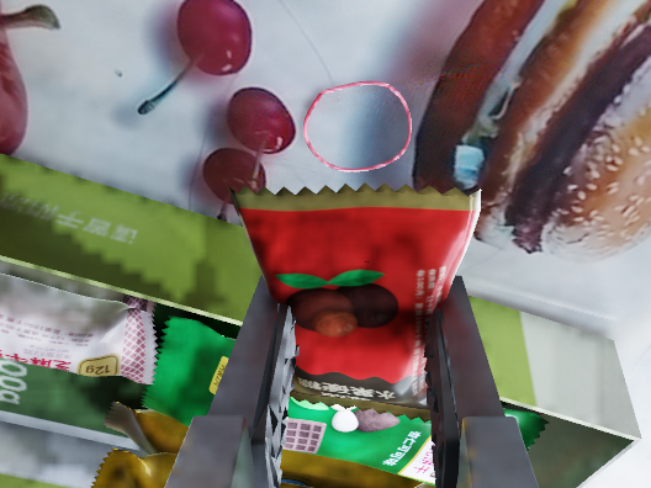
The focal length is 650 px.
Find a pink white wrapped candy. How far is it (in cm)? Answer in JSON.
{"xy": [114, 334], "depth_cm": 18.8}
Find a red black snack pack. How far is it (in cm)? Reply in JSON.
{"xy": [343, 252], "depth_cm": 11.1}
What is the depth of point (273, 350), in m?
0.109
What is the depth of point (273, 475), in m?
0.098
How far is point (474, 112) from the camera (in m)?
0.174
